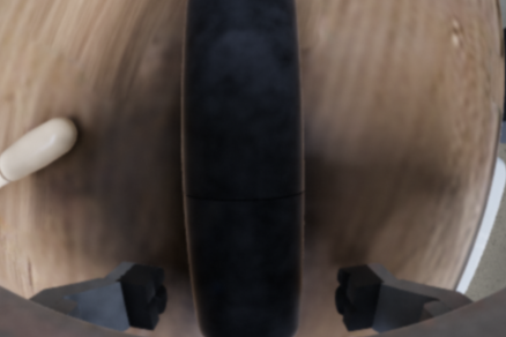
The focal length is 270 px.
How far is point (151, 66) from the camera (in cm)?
9.4
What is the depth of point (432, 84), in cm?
9.7
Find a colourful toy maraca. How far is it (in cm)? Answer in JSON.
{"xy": [44, 147], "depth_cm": 7.7}
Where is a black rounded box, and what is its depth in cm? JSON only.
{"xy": [221, 17], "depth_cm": 7.5}
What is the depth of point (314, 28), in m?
0.096
